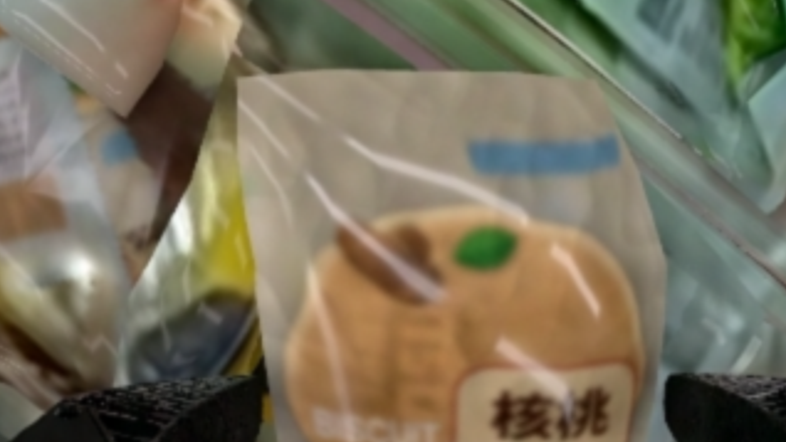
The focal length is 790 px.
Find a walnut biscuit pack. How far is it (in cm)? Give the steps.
Location: (507, 327)
Edges: (255, 288), (664, 288)
Span in pixels = 664 - 255 = 409 px
Real span ≈ 9.3 cm
Depth = focal length · real span / span in pixels = 790 · 9.3 / 409 = 18.0 cm
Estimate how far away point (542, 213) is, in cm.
16.4
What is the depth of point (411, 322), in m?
0.166
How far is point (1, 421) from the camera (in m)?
0.188
